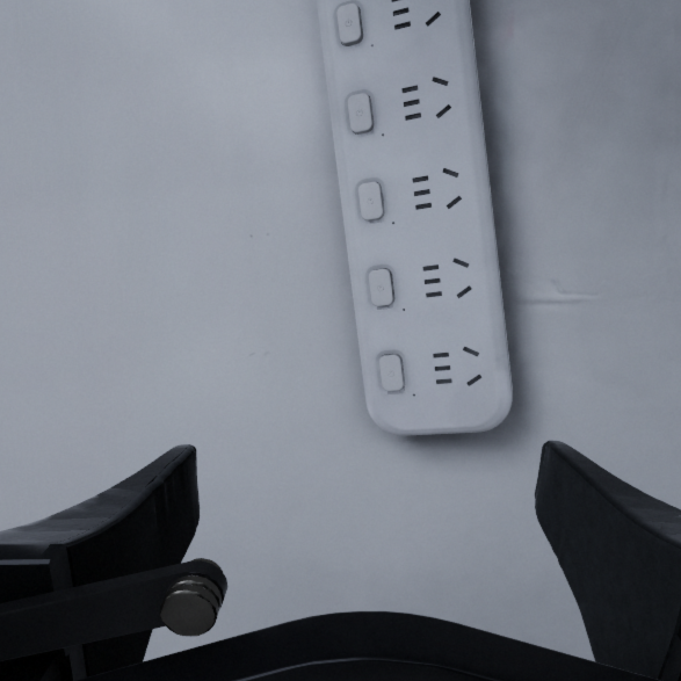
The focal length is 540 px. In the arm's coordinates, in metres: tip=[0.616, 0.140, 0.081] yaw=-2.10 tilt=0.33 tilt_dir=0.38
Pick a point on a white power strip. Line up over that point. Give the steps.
White power strip: at (414, 102)
Going straight down, the gripper lands at: (426, 397)
Offset right in the image ~ -0.006 m
Offset up in the image ~ 0.140 m
Image right, in the arm's axes = (cos(yaw), sin(yaw)) = (cos(-2.10), sin(-2.10)) = (-0.505, -0.863)
Image up, in the arm's axes = (-sin(yaw), cos(yaw)) = (0.863, -0.505)
Move = offset right * image right + offset up * image up = -0.006 * (-0.505, -0.863) + 0.140 * (0.863, -0.505) = (0.124, -0.066) m
Goal = tip + move = (0.616, 0.140) + (0.124, -0.066) = (0.740, 0.074) m
Length of the move = sqrt(0.124**2 + (-0.066)**2) = 0.140 m
Lined up before moving (within 0.02 m)? 0.140 >= 0.02, so no
